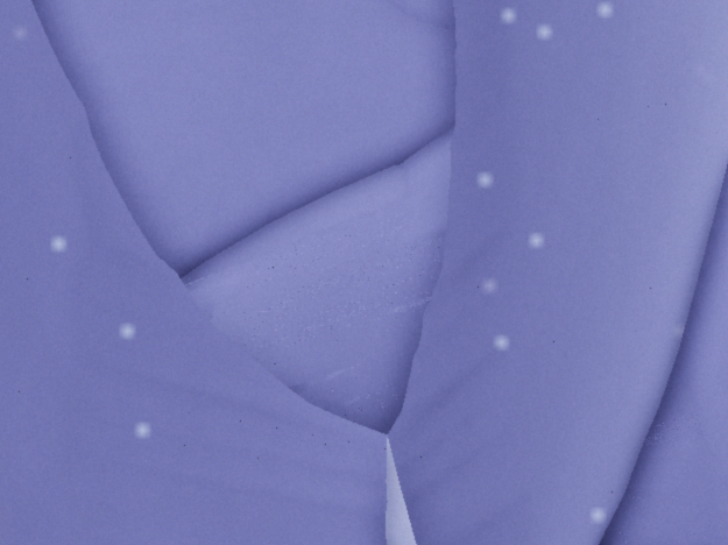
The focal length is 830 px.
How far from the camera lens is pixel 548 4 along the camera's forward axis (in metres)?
0.021

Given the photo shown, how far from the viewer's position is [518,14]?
20 millimetres

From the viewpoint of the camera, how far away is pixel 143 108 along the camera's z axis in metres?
0.046

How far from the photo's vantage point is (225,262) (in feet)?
0.166

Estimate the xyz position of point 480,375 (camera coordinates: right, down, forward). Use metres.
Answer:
(0.003, 0.003, 0.020)

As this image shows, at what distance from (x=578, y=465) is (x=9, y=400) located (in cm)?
1.5

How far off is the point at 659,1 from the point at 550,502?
16 mm

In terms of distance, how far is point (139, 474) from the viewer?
1.9 cm

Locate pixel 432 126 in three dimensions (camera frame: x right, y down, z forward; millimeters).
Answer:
(4, -9, 51)

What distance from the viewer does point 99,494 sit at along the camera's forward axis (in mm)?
20

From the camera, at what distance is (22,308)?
0.018 m

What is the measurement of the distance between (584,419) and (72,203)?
15 millimetres

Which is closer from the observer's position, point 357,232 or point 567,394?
point 567,394

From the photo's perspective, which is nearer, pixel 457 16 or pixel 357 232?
pixel 457 16

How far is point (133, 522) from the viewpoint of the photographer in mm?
20

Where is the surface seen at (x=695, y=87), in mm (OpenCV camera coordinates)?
(12, -7, 31)

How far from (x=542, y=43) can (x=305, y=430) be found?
0.011 m

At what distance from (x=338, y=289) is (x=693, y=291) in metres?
0.018

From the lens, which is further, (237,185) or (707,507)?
(237,185)

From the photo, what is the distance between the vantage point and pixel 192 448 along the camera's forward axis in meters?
0.019
